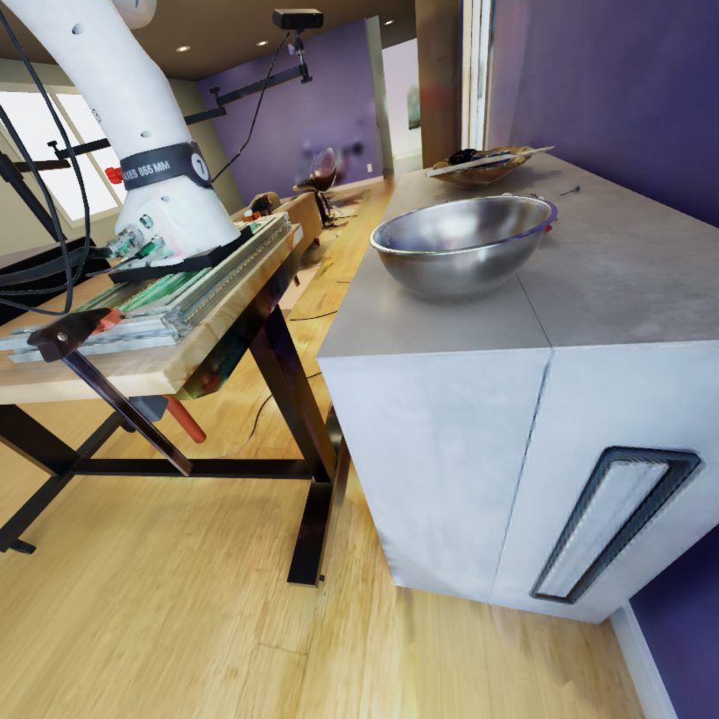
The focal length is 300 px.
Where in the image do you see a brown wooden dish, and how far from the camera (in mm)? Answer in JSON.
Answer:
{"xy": [455, 177], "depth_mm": 755}

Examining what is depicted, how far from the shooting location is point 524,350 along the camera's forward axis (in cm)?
27.6

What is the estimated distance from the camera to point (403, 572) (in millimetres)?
694

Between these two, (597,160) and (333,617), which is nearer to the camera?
(597,160)

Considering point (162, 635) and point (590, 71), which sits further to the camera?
point (162, 635)

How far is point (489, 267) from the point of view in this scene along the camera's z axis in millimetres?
300

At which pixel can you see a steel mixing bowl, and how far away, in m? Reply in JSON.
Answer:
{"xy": [482, 256], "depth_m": 0.290}

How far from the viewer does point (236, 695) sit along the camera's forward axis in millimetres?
642

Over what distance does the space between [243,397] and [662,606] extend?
152.5 cm

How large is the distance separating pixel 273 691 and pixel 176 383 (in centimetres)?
78.9

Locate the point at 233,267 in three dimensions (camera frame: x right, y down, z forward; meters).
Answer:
(-0.212, -0.151, 0.496)

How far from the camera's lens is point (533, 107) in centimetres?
105.0

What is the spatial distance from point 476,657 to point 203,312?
2.919 ft

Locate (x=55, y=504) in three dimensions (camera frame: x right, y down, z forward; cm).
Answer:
(-129.2, 61.4, 118.0)

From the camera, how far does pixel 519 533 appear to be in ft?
1.575

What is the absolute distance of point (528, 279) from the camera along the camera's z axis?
372mm

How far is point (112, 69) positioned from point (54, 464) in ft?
4.604

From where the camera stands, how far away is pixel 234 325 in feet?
1.559

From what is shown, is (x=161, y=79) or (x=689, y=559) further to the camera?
(x=689, y=559)
